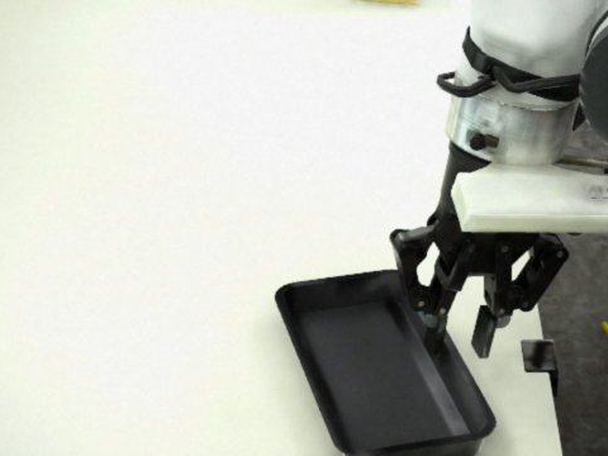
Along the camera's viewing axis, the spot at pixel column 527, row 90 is 1076 mm out.
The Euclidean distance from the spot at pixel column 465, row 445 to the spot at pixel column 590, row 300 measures 1680 mm.
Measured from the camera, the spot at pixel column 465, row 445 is 1155 mm away.
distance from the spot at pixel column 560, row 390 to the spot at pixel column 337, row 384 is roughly 1379 mm
